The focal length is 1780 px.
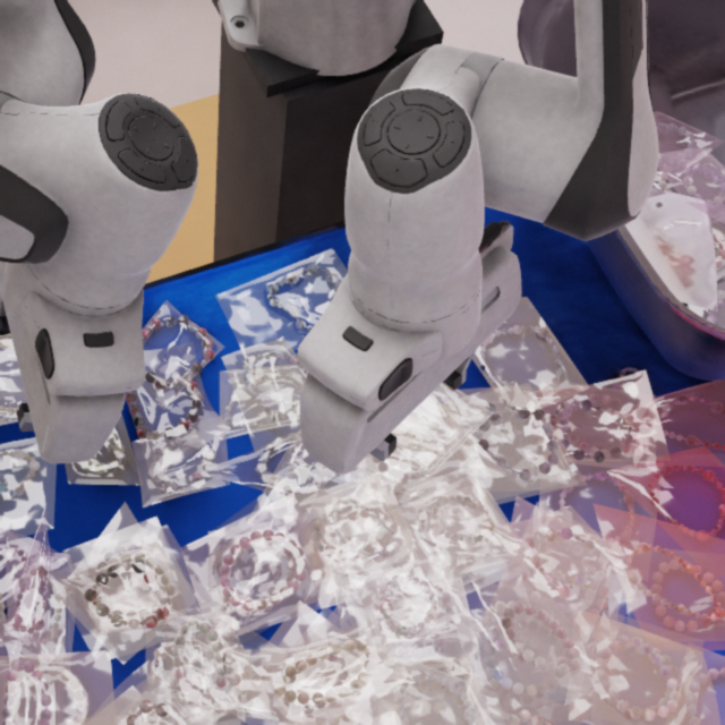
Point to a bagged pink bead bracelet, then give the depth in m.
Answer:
(274, 554), 1.265 m

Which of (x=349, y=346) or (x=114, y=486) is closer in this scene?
(x=349, y=346)

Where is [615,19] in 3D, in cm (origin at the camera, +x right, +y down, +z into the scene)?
(14.9, -20.1, 104.3)

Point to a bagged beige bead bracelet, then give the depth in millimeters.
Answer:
[341, 668], 1198 millimeters

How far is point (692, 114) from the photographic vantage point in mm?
1556

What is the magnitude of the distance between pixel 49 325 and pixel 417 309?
0.242 m

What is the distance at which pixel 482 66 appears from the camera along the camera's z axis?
113.6 centimetres

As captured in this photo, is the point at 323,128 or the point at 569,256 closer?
the point at 569,256

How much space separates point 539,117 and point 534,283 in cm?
35.1

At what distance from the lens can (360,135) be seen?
1.068 m

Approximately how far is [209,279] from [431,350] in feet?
1.052

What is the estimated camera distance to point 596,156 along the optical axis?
3.598 ft

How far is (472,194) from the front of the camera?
3.524ft

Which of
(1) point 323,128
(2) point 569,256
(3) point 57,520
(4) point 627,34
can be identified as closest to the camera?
(4) point 627,34

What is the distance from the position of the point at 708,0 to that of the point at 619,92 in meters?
0.500

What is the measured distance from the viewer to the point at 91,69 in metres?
1.179

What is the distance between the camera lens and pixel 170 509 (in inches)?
51.72

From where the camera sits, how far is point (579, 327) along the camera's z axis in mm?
1431

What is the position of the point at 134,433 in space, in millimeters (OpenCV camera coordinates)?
(-173, 54, 1344)
